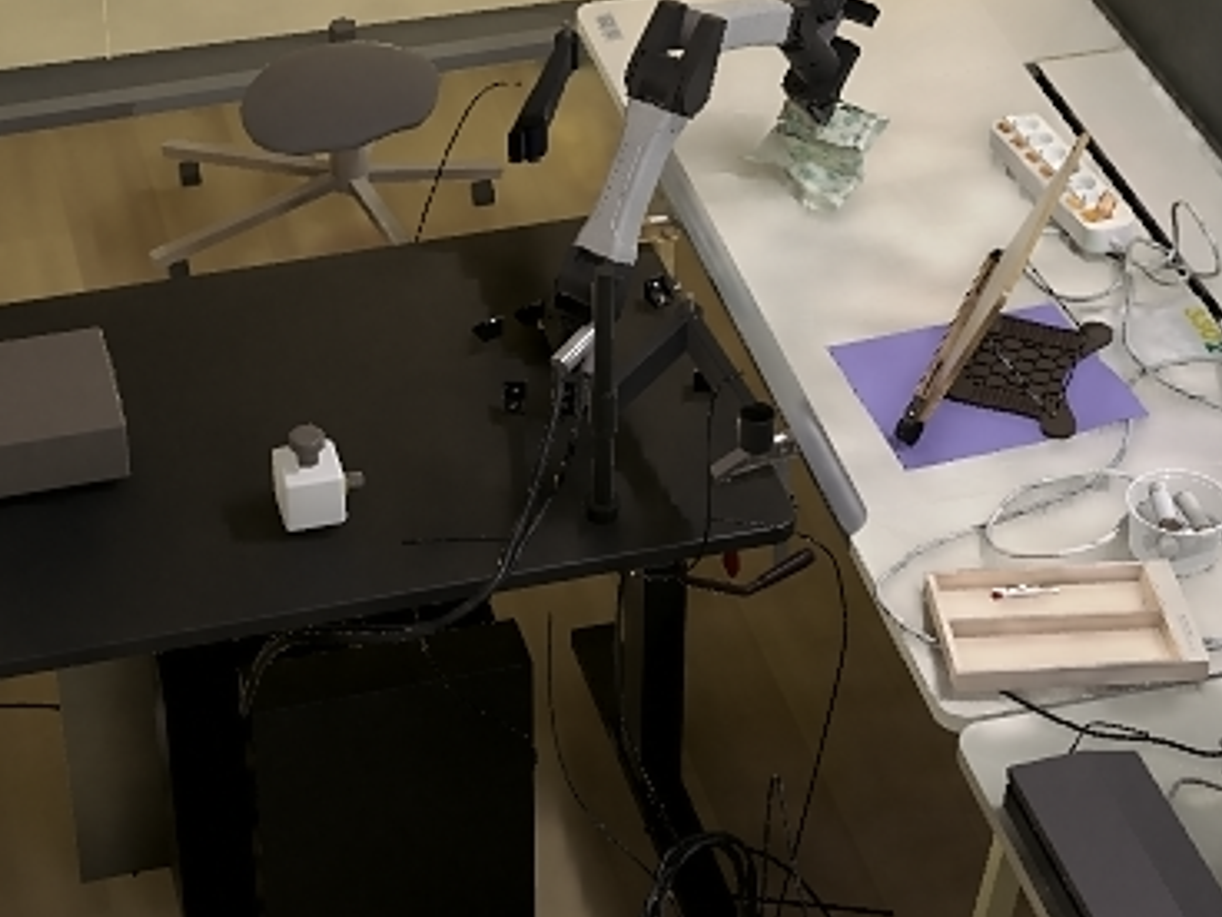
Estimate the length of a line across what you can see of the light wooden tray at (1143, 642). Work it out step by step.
Physical size: about 28.6 cm
Edges: (936, 632), (1191, 619)
Size in the image = sqrt((1191 - 936)^2 + (632 - 619)^2) = 255 px
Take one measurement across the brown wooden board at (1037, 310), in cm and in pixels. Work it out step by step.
Physical size: about 18.3 cm
Edges: (976, 278), (1105, 346)
Size in the image = sqrt((1105 - 976)^2 + (346 - 278)^2) = 146 px
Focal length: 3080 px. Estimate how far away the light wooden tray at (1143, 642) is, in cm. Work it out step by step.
Distance from the camera = focal length * physical size / size in the image = 3080 * 28.6 / 255 = 345.4 cm
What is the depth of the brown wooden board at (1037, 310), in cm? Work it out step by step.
Distance from the camera = focal length * physical size / size in the image = 3080 * 18.3 / 146 = 386.1 cm
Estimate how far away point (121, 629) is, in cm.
346.5
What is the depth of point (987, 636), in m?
3.454
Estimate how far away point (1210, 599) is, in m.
3.511
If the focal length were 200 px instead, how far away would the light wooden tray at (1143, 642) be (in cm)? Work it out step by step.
Distance from the camera = focal length * physical size / size in the image = 200 * 28.6 / 255 = 22.4 cm
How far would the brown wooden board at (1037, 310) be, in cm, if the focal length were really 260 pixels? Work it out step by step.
Distance from the camera = focal length * physical size / size in the image = 260 * 18.3 / 146 = 32.6 cm
